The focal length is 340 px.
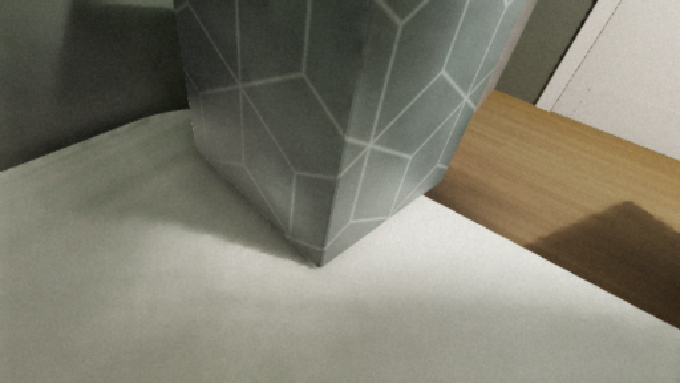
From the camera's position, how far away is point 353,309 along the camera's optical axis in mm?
152

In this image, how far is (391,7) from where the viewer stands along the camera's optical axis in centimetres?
9.2

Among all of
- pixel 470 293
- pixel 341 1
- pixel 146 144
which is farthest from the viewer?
pixel 146 144

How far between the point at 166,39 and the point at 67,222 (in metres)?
0.13

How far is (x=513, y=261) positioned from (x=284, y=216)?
0.417 feet

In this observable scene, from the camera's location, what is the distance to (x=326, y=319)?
146mm

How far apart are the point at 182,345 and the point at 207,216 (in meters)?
0.07

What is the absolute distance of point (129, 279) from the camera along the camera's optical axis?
0.15 meters

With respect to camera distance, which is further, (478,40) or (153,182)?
(153,182)

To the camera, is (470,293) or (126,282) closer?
(126,282)

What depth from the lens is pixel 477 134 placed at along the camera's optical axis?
5.742ft

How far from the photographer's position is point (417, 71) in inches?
4.80

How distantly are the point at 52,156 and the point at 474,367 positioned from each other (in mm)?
243

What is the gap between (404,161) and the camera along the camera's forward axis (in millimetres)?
162

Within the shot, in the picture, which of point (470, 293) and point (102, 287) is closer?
point (102, 287)

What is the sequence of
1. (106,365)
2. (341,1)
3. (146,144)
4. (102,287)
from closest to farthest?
(341,1) < (106,365) < (102,287) < (146,144)

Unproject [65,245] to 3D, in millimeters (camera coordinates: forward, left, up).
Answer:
(153, 124, -24)

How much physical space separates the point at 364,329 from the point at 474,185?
1.40 m

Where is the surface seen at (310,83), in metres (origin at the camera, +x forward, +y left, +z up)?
(0.114, 0.010, 0.036)

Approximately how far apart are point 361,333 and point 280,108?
0.10 meters

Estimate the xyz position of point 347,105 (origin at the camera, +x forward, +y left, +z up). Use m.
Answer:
(0.106, -0.002, 0.027)

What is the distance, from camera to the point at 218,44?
0.14 metres

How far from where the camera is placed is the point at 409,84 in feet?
0.40
